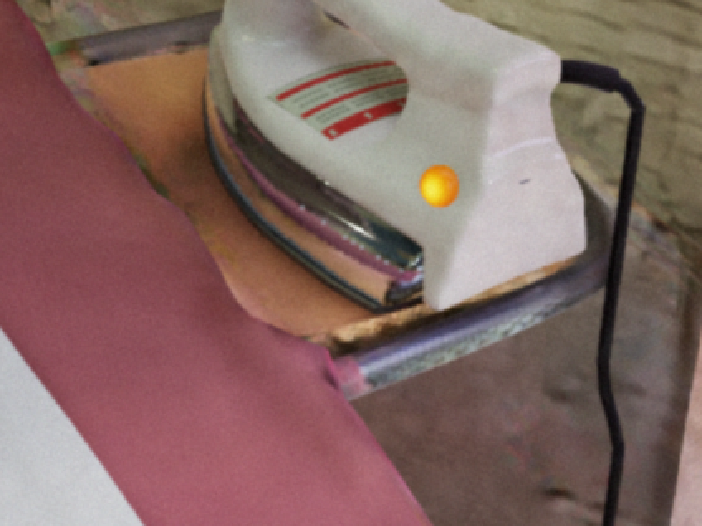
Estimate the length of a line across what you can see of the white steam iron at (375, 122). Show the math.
True span: about 12.3 cm
Edges: (293, 260), (445, 6)
Span in pixels = sqrt((445 - 293)^2 + (260 - 6)^2) = 296 px
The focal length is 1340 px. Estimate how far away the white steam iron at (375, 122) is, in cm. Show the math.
Depth = focal length * true span / span in pixels = 1340 * 12.3 / 296 = 55.7 cm
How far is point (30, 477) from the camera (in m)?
0.411
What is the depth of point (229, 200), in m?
0.587
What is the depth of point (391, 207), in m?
0.512
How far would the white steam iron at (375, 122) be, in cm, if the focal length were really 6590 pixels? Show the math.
Depth = focal length * true span / span in pixels = 6590 * 12.3 / 296 = 273.8 cm
